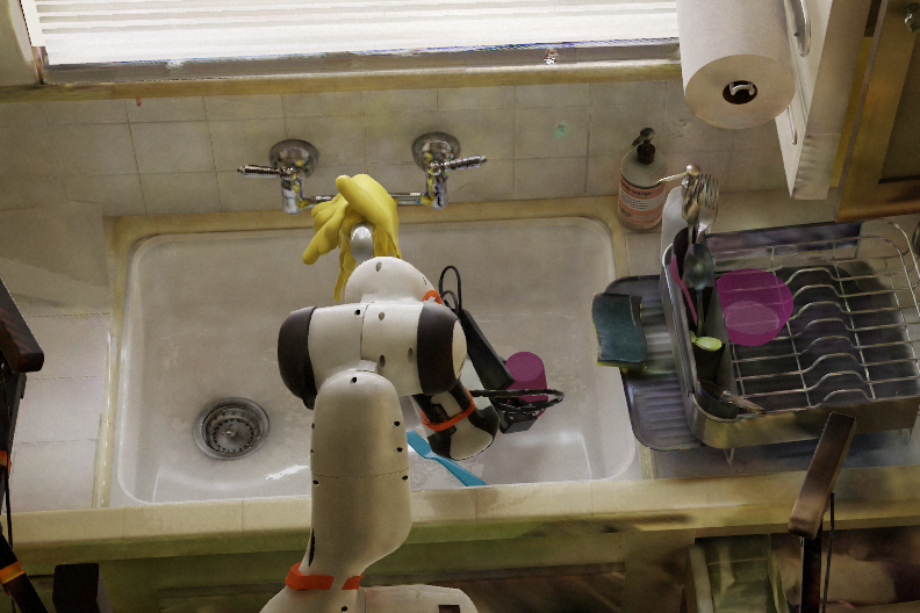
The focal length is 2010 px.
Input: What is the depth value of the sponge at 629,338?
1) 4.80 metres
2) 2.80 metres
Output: 2)
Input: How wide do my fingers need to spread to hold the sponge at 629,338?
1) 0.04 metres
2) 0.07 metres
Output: 2)
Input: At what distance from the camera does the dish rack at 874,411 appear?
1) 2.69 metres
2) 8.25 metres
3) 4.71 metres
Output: 1)
